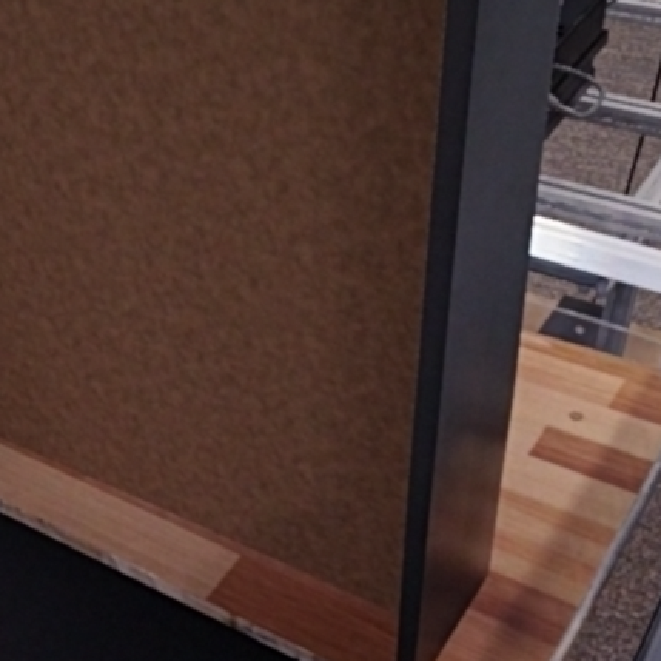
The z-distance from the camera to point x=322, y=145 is 43.9 cm.
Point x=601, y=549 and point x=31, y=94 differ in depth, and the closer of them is point x=31, y=94.
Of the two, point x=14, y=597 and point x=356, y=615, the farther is point x=14, y=597.
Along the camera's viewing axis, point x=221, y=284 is 50.9 cm out.
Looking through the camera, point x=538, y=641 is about 57.2 cm away.
